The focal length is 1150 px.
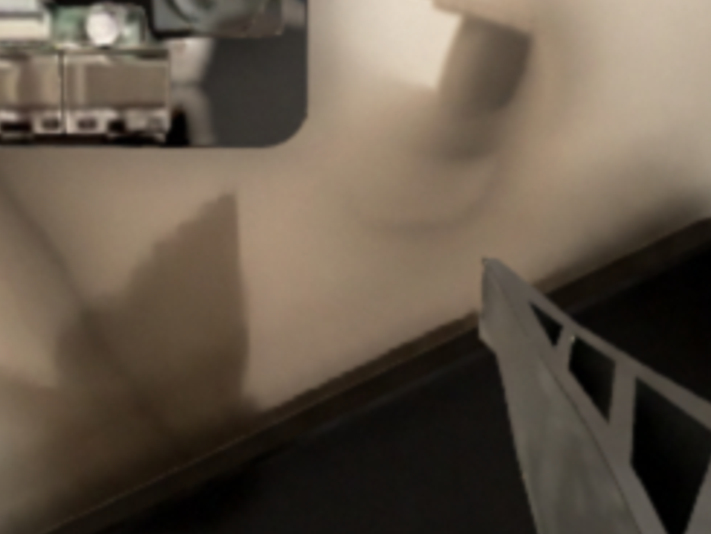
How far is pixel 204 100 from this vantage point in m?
0.198

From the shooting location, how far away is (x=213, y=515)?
0.232 meters

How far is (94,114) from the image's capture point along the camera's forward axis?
18.9cm

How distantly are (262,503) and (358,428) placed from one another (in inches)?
0.97

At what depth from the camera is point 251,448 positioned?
218mm

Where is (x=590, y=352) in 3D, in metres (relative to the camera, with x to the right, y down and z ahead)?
(0.024, 0.009, 0.123)

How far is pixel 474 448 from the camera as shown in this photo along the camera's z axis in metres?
0.233

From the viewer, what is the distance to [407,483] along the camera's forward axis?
0.234 metres

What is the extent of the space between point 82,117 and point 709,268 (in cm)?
12.0

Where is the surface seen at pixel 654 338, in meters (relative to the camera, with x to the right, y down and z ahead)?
(0.056, 0.013, 0.229)

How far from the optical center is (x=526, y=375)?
0.124 metres

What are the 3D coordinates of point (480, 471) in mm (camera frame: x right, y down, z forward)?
(24, 40, 234)

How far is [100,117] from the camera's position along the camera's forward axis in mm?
189

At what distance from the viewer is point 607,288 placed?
0.211 metres
